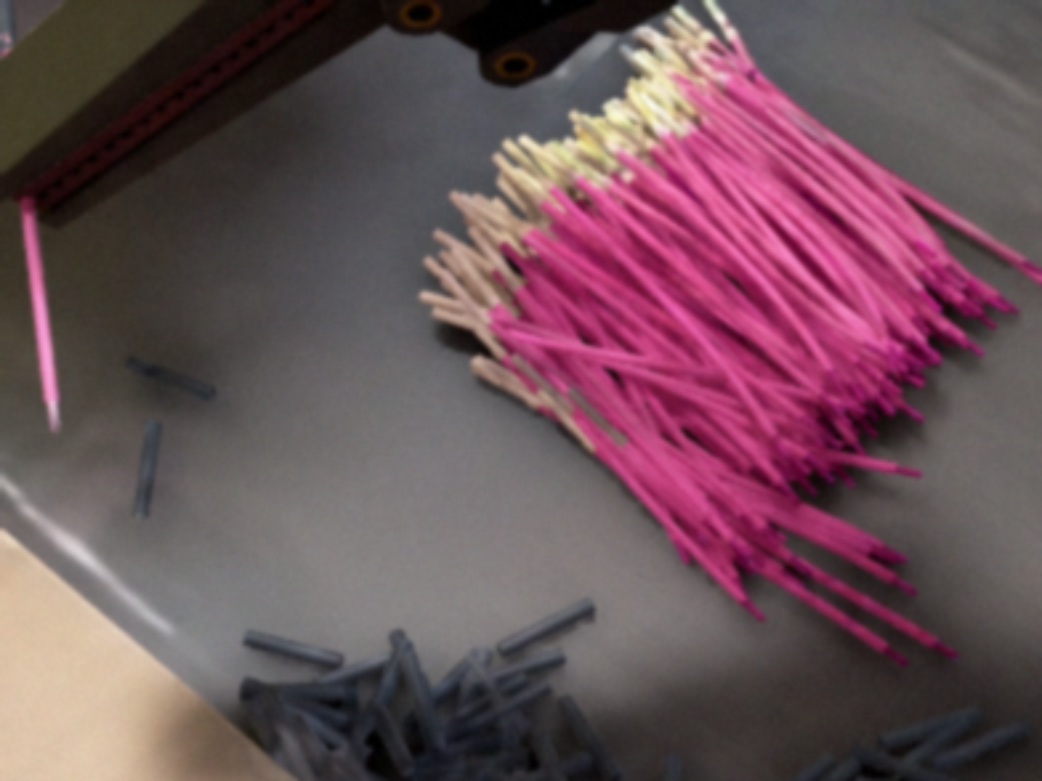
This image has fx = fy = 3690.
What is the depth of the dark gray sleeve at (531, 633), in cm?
70.3
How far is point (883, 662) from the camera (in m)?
0.695
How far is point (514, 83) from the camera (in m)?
0.552
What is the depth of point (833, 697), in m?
0.691
